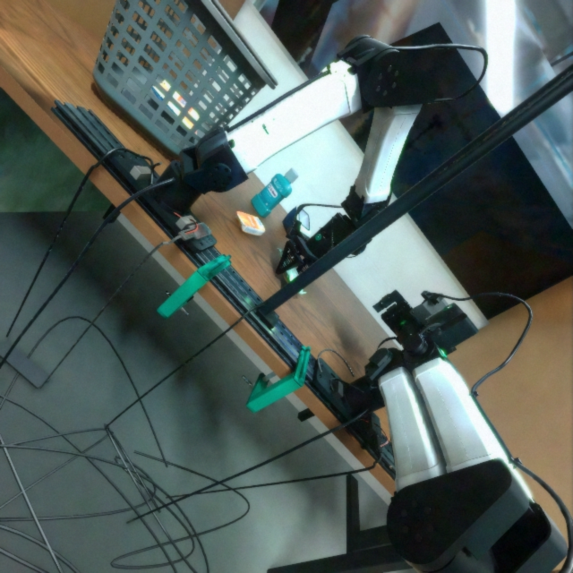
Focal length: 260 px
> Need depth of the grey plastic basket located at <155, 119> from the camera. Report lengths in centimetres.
52.8 cm
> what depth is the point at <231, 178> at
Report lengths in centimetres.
39.9 cm
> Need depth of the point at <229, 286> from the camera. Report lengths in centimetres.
44.6 cm
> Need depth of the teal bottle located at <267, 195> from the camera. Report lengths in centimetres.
82.3 cm
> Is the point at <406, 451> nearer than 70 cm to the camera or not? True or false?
True
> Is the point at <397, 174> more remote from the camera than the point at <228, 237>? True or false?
True
